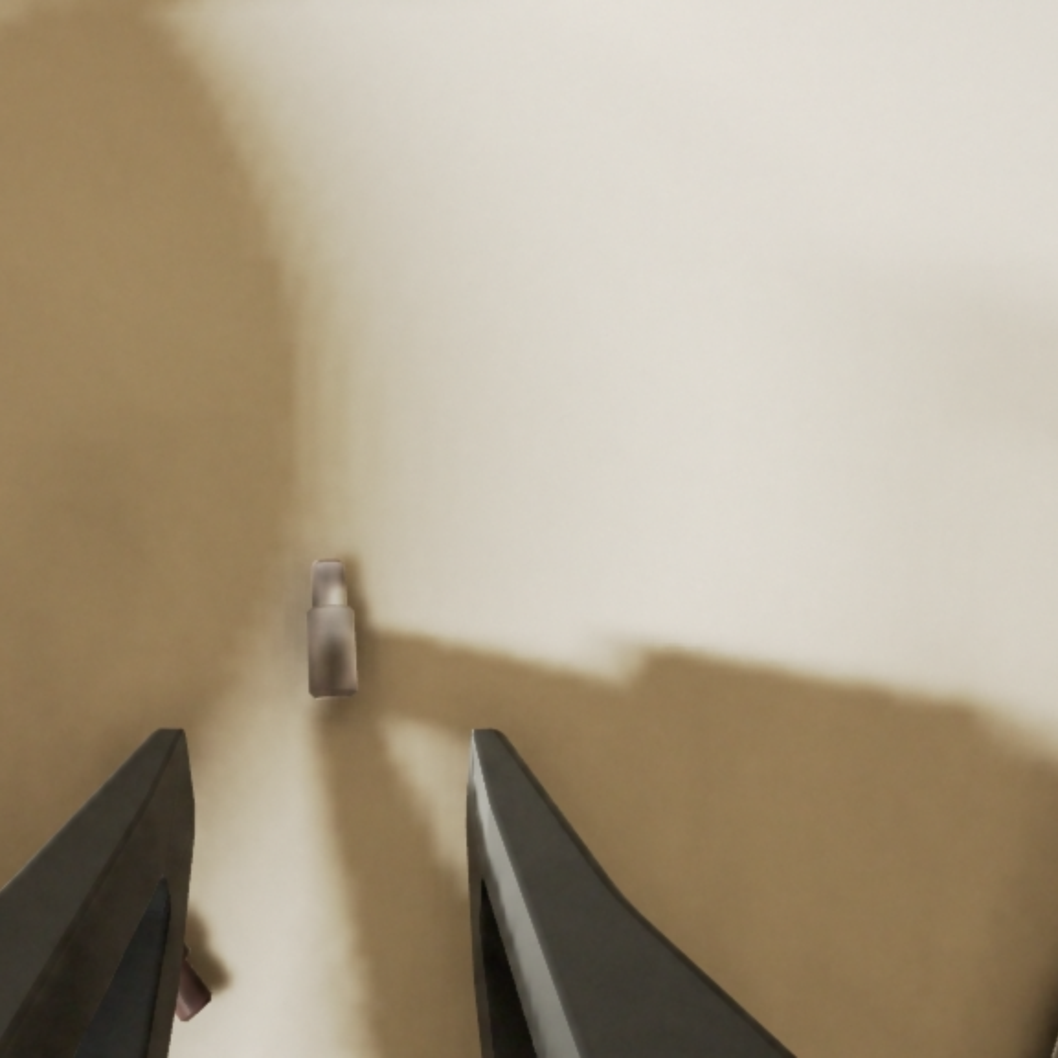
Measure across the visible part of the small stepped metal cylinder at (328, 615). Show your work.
Real size ≈ 2.0 cm
Opposite edges: (326, 558), (333, 699)
Size in pixels = √((333 − 326)² + (699 − 558)²) = 141 px
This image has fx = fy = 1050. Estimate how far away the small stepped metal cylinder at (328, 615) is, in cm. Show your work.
Depth = focal length × real size / size in pixels = 1050 × 2.0 / 141 = 14.9 cm
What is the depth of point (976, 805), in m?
0.145
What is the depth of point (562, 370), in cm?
16.1
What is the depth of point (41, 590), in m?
0.153
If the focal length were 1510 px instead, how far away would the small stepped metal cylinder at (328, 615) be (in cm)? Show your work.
Depth = focal length × real size / size in pixels = 1510 × 2.0 / 141 = 21.4 cm
